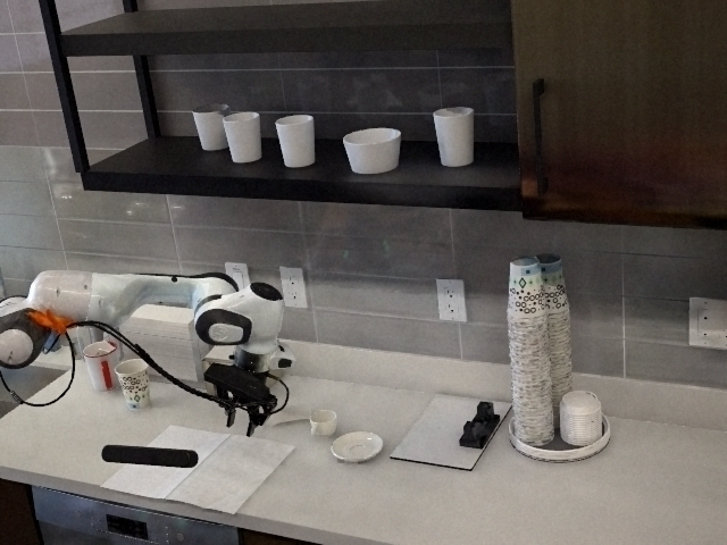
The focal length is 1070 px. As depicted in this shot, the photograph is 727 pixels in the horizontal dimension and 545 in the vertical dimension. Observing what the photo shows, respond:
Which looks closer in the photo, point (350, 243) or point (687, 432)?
point (687, 432)

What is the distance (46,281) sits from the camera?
6.733 ft

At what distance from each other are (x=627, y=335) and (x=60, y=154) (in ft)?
5.236

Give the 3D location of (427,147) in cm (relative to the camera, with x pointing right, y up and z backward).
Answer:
(14.4, 28.2, -241.2)

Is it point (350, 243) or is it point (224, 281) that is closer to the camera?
point (224, 281)

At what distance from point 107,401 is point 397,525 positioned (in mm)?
1011

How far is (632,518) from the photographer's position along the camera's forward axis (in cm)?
215.3

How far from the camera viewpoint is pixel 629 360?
96.65 inches

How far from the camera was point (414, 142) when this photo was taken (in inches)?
96.81

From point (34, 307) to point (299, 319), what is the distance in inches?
35.65

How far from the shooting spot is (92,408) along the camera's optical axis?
284.1 centimetres

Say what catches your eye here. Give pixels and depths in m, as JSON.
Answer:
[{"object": "white flat board", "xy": [441, 430], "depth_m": 2.532}, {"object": "white cup", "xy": [242, 143], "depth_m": 2.425}, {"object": "round white tray", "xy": [551, 451], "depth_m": 2.358}]

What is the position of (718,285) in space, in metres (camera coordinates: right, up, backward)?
(0.759, -0.028, -2.296)

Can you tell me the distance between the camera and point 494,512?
2220 mm

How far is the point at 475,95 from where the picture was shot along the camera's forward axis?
236.7 centimetres

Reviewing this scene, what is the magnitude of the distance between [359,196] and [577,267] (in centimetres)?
54.4

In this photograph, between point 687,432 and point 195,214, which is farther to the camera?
point 195,214

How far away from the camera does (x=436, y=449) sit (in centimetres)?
246.0
